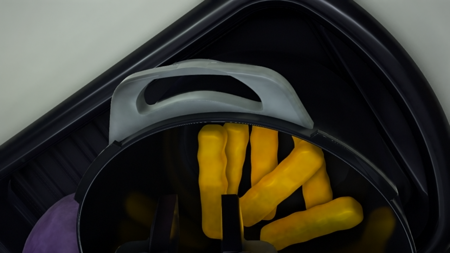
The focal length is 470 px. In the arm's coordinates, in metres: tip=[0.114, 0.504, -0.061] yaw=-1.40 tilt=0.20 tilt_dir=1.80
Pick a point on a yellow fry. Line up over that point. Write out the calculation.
Yellow fry: pixel (211, 216)
Going straight down, the gripper lands at: (213, 186)
Offset right in the image: about -0.001 m
Offset up in the image: about -0.015 m
Image right, in the arm's axes = (cos(yaw), sin(yaw)) = (cos(-1.40), sin(-1.40)) = (0.170, -0.985)
Image up, in the arm's axes = (-sin(yaw), cos(yaw)) = (0.985, 0.170)
Move = offset right * image right + offset up * image up = -0.001 * (0.170, -0.985) + (-0.015) * (0.985, 0.170) = (-0.015, -0.002) m
New position = tip + move = (0.114, 0.504) + (-0.015, -0.002) = (0.099, 0.502) m
Distance to move = sqrt((-0.015)^2 + (-0.002)^2) = 0.015 m
Already lined up (within 0.02 m)? 0.015 < 0.02, so yes
